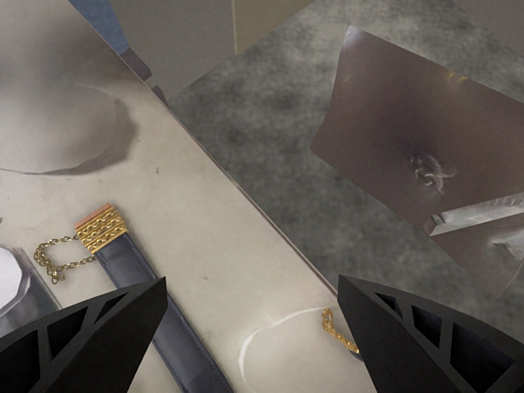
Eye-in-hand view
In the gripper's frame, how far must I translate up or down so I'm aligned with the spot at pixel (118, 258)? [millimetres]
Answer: Move 61 mm down.
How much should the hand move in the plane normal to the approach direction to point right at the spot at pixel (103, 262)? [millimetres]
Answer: The in-plane displacement from the gripper axis to the spot at pixel (103, 262) amounts to 130 mm left and 64 mm down.
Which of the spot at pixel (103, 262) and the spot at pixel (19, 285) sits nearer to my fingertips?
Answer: That would be the spot at pixel (103, 262).
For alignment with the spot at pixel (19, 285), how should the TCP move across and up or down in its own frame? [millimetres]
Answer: It's 200 mm left and 80 mm down in the gripper's frame.
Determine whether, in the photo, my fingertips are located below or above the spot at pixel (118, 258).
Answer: In the photo, the fingertips are below the spot at pixel (118, 258).
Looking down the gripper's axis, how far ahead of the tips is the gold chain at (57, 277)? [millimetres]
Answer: The gold chain at (57, 277) is 173 mm ahead.
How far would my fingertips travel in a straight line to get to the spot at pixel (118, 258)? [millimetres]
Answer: That's about 222 mm.
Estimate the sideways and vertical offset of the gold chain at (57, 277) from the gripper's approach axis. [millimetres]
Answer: It's 169 mm left and 76 mm down.
